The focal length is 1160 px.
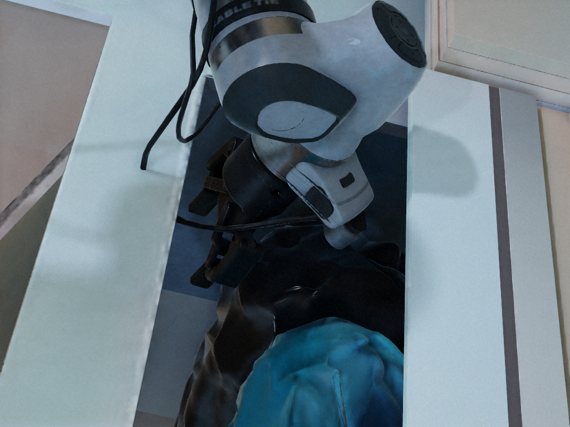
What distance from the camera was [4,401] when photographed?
84.3cm

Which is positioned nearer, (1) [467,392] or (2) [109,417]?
(2) [109,417]

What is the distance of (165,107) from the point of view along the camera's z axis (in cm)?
109.6

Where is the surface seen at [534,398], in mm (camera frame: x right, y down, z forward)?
(199, 148, 925)

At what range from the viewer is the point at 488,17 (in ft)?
3.94

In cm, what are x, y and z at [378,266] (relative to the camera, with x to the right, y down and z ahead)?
(9.8, 5.5, 121.3)

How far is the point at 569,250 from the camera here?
1.08 m

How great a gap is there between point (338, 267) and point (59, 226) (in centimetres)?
31.6

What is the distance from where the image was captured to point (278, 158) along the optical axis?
3.425 ft

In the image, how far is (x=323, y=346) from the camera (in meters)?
1.04

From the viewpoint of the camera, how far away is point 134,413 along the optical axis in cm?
86.3

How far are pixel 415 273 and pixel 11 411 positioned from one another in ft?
1.16

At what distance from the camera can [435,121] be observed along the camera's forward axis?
1129 millimetres

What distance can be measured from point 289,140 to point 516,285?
235 millimetres

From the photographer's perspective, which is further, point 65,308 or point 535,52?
point 535,52

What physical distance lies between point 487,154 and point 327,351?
253 mm
